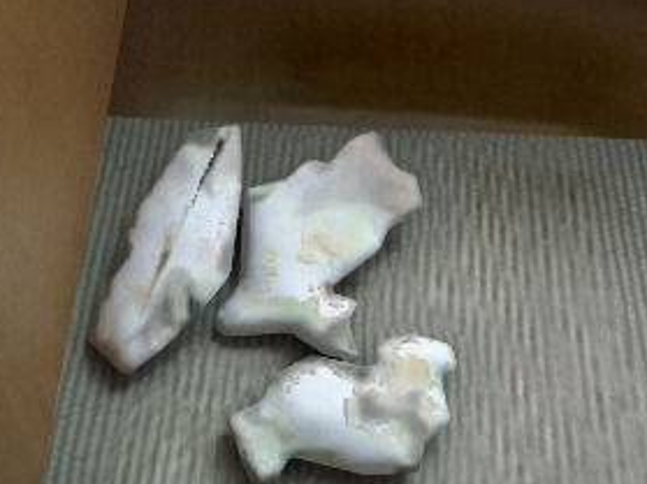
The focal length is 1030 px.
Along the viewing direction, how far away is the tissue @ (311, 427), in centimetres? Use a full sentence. The scene depth at the tissue @ (311, 427) is 50.6 centimeters.
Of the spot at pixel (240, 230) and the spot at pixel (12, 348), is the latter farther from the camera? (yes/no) no
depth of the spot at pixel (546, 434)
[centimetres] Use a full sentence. The spot at pixel (546, 434) lies at roughly 54.9 centimeters from the camera.
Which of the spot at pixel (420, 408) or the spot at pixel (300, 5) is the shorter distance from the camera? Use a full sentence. Of the spot at pixel (420, 408) and the spot at pixel (300, 5), the lower depth value goes to the spot at pixel (420, 408).
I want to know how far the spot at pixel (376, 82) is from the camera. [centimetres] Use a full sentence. From the viewpoint of this photo, the spot at pixel (376, 82) is 69.9 centimeters away.
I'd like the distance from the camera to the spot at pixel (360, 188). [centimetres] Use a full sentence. By my estimate, the spot at pixel (360, 188) is 58.0 centimeters from the camera.
